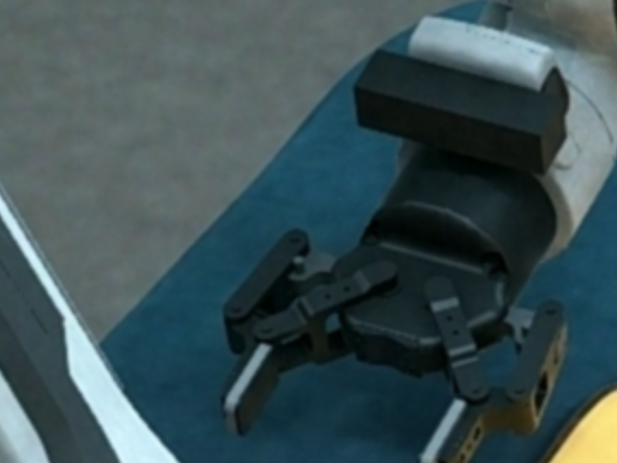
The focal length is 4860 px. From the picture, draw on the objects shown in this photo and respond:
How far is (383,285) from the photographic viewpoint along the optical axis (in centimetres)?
212.8

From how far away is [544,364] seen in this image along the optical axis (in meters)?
2.09

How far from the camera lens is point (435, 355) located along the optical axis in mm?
2114

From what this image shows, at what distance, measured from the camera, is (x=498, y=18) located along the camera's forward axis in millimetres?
2215

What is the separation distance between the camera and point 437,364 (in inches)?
83.40

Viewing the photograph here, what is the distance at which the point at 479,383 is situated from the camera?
6.848ft

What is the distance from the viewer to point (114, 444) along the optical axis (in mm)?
1493
